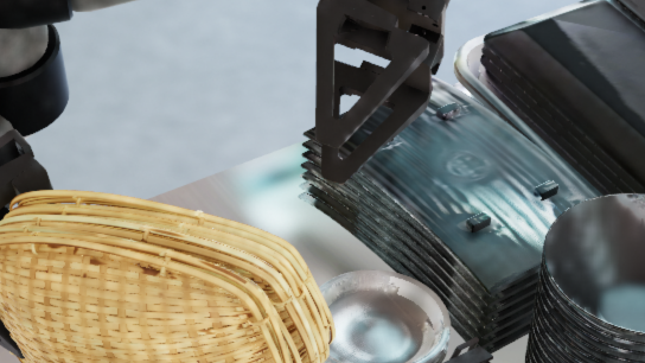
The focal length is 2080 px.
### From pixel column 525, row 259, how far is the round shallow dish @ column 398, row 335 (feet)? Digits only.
0.3

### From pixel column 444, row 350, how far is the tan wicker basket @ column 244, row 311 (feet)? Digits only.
1.3

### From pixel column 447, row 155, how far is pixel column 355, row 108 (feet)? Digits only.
1.2

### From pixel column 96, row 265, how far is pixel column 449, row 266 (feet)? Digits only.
1.4

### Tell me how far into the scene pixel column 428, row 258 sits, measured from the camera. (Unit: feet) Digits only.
4.9

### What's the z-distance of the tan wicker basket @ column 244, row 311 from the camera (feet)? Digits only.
3.5

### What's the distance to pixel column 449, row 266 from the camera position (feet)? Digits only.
4.8

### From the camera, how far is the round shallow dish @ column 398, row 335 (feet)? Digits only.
4.8

